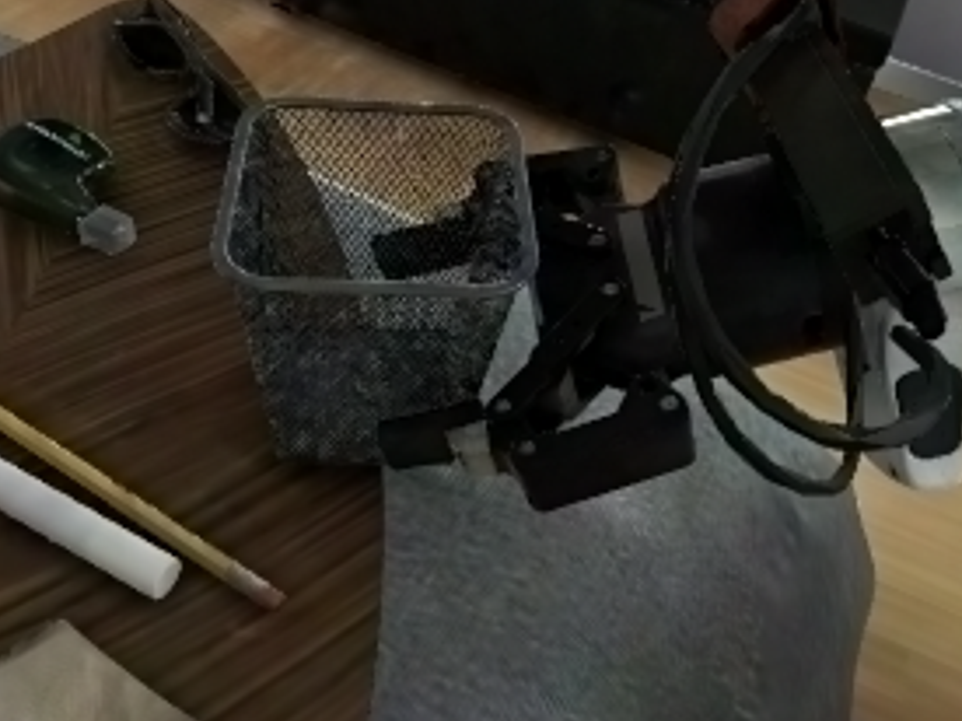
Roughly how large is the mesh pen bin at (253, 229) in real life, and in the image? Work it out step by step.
True span ≈ 13.5 cm
Edges: (374, 101), (374, 464)
Span in the image = 464 - 101 = 363 px
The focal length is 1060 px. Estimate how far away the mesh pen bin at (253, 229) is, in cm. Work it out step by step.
Distance = focal length · true span / span in the image = 1060 · 13.5 / 363 = 39.4 cm
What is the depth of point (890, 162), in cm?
26.8
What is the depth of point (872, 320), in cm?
35.3
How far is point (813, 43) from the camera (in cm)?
30.9
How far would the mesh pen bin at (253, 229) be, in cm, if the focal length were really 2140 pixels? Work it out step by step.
Distance = focal length · true span / span in the image = 2140 · 13.5 / 363 = 79.6 cm
